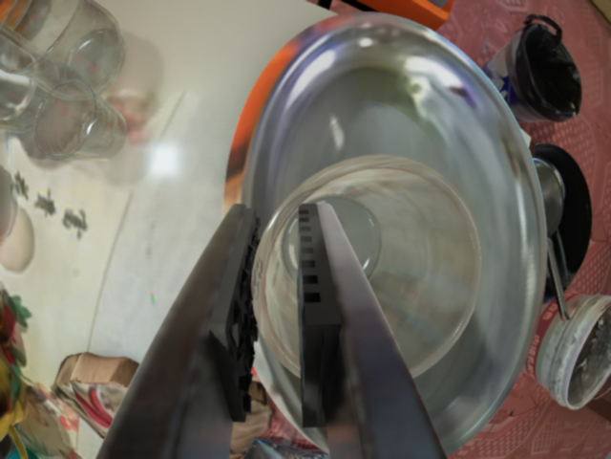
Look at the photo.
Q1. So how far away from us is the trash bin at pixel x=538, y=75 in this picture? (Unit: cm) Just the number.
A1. 67

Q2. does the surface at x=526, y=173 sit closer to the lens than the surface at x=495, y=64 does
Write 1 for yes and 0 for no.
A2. 1

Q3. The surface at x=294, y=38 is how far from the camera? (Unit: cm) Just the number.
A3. 16

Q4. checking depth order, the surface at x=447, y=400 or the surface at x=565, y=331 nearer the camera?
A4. surface at x=447, y=400

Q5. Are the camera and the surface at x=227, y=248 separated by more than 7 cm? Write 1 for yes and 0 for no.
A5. 0

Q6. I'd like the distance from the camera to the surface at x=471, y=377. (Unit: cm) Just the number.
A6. 24

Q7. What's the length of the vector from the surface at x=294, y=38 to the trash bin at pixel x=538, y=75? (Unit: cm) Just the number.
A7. 92

